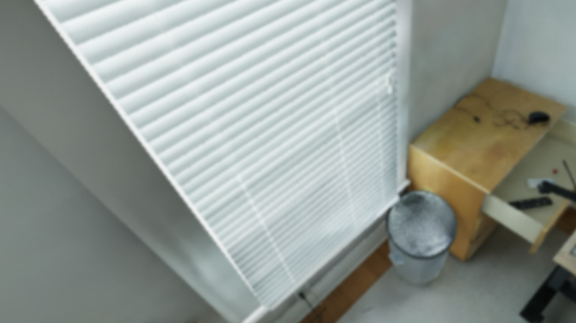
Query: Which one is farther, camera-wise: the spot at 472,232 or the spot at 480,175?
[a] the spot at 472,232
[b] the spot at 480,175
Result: [a] the spot at 472,232
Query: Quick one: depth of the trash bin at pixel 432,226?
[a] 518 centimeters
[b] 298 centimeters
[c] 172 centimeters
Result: [c] 172 centimeters
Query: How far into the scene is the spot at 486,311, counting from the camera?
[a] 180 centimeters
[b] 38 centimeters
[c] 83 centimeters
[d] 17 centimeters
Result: [a] 180 centimeters
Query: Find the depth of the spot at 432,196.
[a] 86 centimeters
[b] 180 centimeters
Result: [b] 180 centimeters
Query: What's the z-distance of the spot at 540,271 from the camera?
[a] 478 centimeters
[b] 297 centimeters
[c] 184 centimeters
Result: [c] 184 centimeters
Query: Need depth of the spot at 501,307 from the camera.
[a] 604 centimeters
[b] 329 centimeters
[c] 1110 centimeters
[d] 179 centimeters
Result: [d] 179 centimeters
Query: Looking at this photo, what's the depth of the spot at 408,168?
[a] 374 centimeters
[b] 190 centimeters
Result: [b] 190 centimeters
